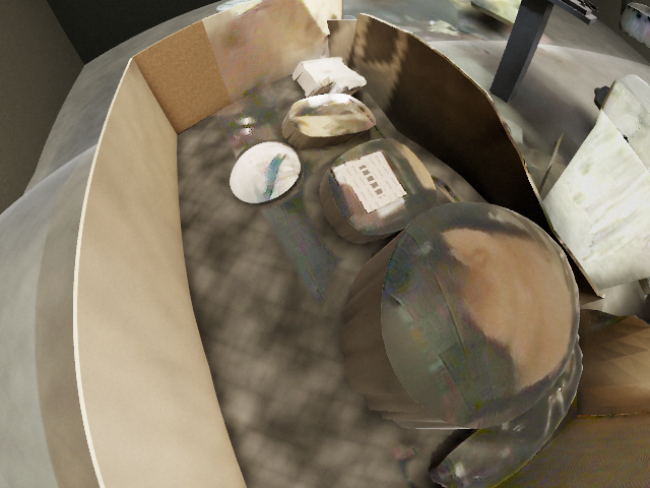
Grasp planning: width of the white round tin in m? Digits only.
0.095
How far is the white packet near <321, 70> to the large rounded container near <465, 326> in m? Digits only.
0.393
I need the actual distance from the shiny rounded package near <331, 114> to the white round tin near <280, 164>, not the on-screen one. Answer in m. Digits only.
0.090
